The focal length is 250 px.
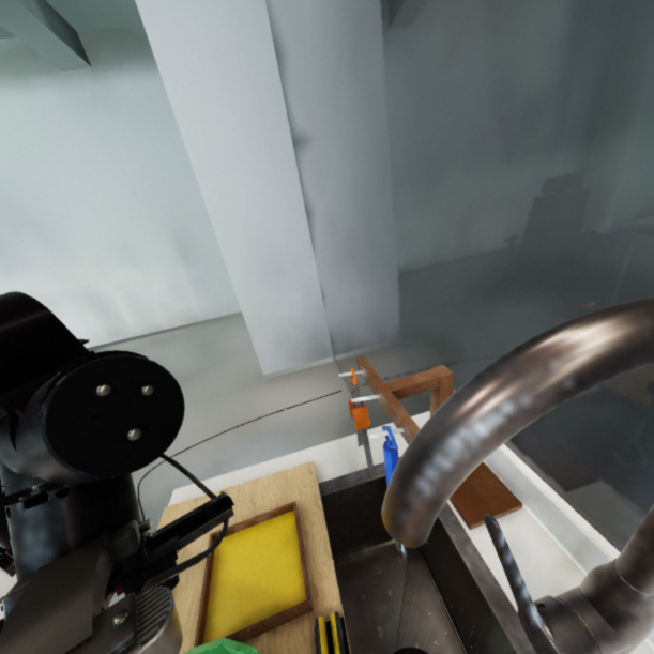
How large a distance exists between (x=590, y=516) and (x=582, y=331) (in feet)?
1.22

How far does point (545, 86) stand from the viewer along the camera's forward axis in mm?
232

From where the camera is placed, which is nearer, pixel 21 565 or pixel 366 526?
pixel 21 565

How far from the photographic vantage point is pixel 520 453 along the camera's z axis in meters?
0.37

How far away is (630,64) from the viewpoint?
0.593 ft

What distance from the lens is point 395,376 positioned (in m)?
0.81

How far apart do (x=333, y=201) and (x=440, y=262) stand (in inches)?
28.76

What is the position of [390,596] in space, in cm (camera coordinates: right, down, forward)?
(11.4, 49.3, 44.2)

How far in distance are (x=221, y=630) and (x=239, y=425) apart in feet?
5.19

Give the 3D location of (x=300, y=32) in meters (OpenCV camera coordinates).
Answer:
(-0.099, -1.057, 0.921)

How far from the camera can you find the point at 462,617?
1.199 feet

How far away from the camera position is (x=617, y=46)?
0.607ft

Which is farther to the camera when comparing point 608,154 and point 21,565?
point 608,154

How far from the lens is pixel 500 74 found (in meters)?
0.27

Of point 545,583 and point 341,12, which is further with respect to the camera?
point 341,12

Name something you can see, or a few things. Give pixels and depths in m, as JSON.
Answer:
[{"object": "faucet handle", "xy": [575, 649], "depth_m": 0.195}, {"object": "rack", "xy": [386, 394], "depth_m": 0.310}]

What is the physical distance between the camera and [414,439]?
0.10m

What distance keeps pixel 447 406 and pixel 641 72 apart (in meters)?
0.28
